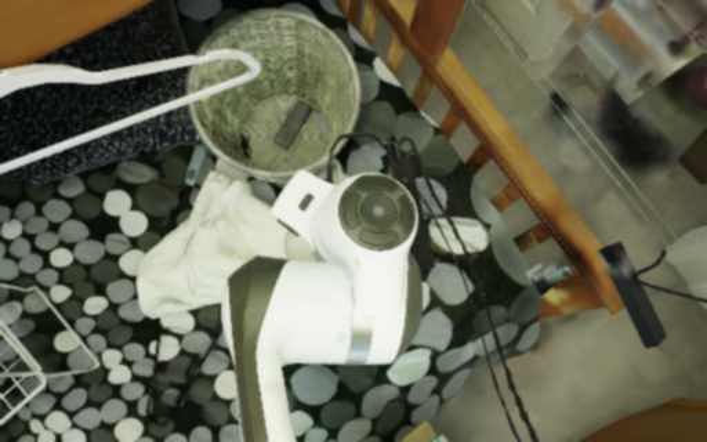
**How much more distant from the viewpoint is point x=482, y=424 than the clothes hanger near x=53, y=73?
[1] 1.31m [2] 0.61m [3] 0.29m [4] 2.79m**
1

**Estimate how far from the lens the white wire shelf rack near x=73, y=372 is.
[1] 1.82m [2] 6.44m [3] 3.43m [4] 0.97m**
4

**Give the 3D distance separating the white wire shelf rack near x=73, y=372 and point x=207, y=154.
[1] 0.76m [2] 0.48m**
2

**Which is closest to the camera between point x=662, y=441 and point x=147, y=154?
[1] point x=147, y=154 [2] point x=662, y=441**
1

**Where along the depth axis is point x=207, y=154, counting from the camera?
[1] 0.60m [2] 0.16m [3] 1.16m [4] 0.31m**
3

